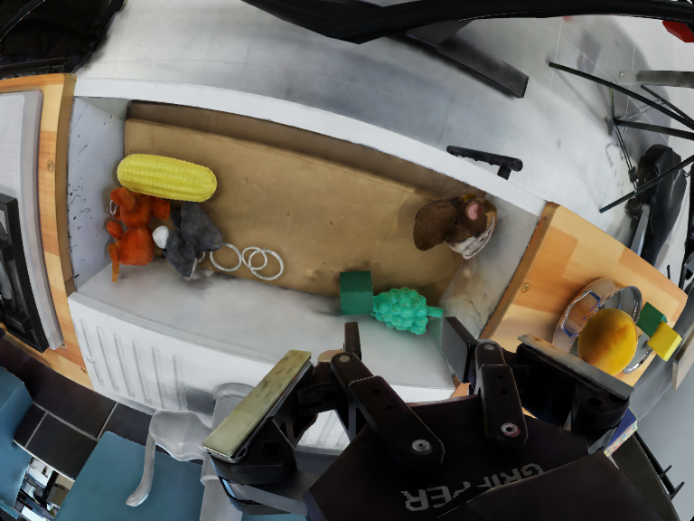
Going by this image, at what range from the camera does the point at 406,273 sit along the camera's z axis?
284 millimetres

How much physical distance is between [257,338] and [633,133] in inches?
52.18

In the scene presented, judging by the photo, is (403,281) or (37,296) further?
(403,281)

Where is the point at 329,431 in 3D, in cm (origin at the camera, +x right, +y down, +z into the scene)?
(-1.6, 15.1, 23.2)

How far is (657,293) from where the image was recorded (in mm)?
207

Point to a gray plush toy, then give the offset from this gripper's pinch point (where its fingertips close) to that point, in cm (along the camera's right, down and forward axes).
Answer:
[206, 241], offset (-14.3, -5.6, 5.5)

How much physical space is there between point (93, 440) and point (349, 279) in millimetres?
289

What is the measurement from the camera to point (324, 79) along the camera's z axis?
0.600 metres

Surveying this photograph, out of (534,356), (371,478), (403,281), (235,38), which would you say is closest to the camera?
(371,478)

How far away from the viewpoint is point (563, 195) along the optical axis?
754 mm

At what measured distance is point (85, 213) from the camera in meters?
0.167

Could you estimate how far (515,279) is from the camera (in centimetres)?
18.6

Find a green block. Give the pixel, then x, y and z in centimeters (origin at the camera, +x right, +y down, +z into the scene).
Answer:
[358,287], at (1.0, 2.3, 26.0)

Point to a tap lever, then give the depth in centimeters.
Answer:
(150, 450), 13.5 centimeters

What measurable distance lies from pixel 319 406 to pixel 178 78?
793 millimetres

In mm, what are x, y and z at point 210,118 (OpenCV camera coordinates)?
(-108, -112, 198)

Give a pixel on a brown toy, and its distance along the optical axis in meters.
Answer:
[448, 221], 0.206 meters

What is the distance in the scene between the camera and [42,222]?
134 mm

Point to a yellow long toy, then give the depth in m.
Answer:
(165, 184), 0.188 m

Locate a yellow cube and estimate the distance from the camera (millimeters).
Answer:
(661,338), 178 millimeters

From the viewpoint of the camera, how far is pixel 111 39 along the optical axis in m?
0.468

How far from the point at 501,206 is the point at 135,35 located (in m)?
0.918

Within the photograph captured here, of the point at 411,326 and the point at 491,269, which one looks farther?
the point at 411,326
